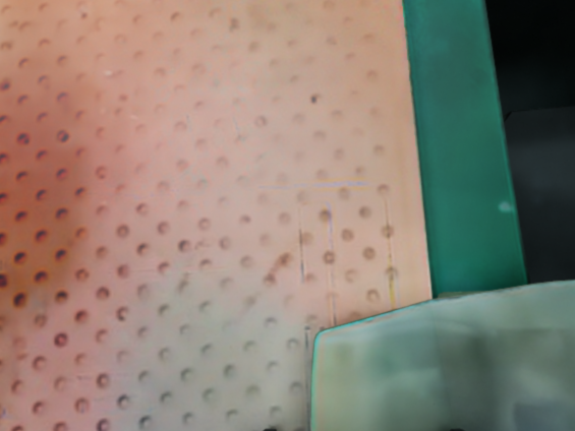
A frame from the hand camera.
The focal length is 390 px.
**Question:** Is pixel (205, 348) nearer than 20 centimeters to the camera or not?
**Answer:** Yes

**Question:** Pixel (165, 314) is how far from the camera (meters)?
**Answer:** 0.103 meters

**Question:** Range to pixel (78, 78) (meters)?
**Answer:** 0.105 meters

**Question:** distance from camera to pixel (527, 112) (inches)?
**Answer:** 21.7 inches

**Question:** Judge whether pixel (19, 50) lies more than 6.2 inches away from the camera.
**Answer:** No

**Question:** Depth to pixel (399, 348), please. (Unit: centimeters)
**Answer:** 9.2 centimeters

